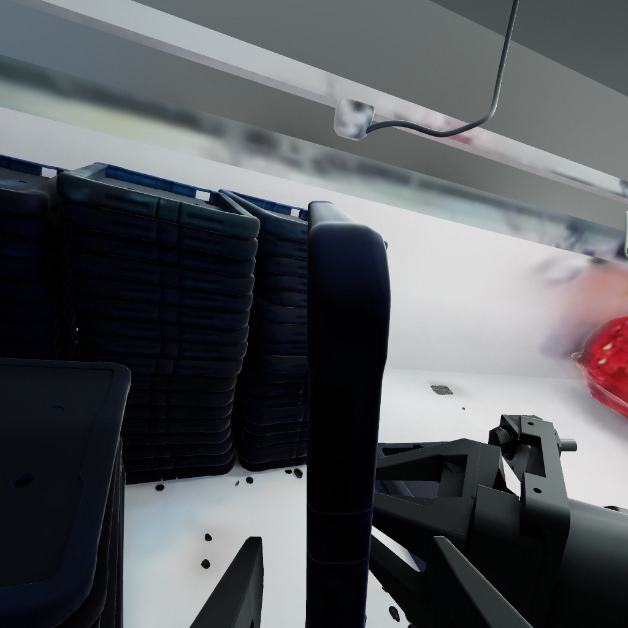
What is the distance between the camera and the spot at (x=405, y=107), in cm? approx. 39.8 cm
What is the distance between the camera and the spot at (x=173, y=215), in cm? approx. 29.8 cm
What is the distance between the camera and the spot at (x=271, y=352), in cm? approx. 41.0 cm
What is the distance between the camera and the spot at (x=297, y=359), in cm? approx. 42.2 cm
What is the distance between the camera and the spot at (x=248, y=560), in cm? approx. 8.0 cm
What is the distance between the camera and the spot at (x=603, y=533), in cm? approx. 14.8 cm
